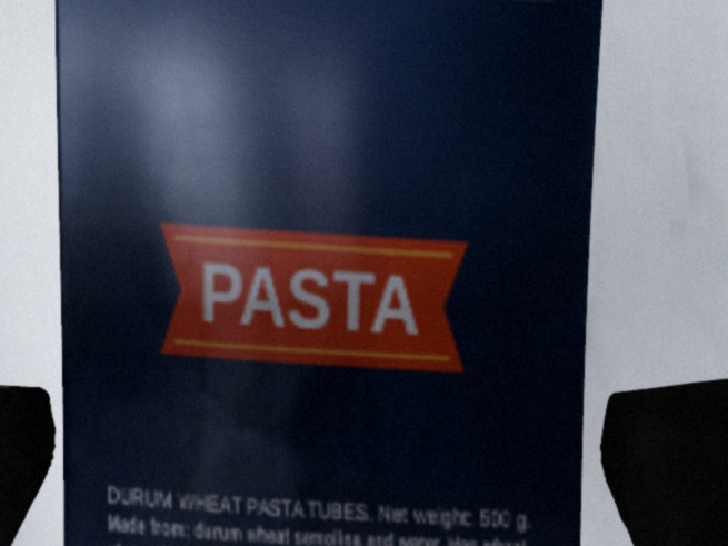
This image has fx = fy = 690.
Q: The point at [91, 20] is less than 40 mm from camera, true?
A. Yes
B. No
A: B
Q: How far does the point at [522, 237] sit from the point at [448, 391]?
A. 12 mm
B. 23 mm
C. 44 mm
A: B
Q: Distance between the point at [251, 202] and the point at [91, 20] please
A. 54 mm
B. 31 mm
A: B
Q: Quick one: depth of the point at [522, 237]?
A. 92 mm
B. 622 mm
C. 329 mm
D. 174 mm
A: A
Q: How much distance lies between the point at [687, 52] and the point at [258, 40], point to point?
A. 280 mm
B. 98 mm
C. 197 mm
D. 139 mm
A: C
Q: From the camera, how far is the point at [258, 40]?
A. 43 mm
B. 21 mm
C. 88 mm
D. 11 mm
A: C
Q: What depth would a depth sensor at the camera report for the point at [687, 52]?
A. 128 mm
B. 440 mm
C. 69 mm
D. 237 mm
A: D
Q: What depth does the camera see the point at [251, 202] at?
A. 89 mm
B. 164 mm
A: A
